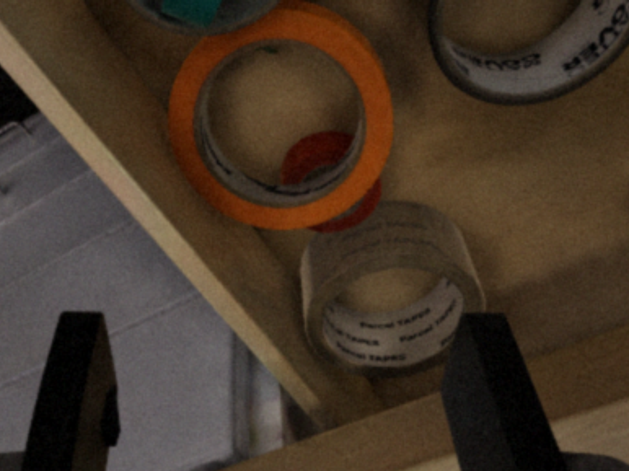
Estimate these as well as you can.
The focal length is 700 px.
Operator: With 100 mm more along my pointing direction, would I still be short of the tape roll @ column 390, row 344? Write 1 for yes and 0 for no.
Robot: 1
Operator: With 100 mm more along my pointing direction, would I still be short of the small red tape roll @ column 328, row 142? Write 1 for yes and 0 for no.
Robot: 1
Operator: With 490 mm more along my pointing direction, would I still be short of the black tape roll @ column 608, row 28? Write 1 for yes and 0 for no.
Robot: 0
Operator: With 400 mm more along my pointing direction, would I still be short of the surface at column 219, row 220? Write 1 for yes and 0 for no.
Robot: 0
